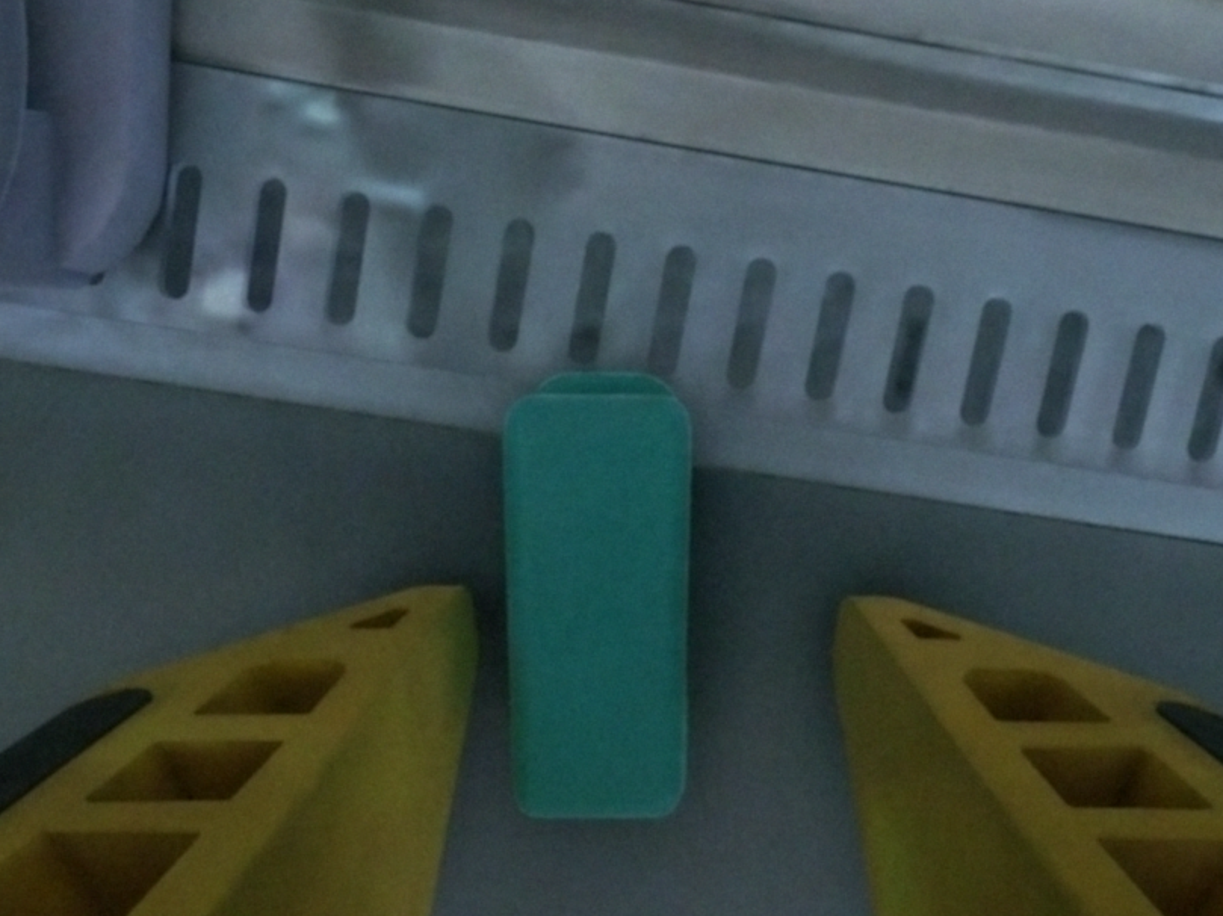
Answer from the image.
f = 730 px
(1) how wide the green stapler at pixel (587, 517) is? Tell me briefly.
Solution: It's about 0.8 inches across.
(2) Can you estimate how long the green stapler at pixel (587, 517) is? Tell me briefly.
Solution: Around 2.1 inches, longest side.
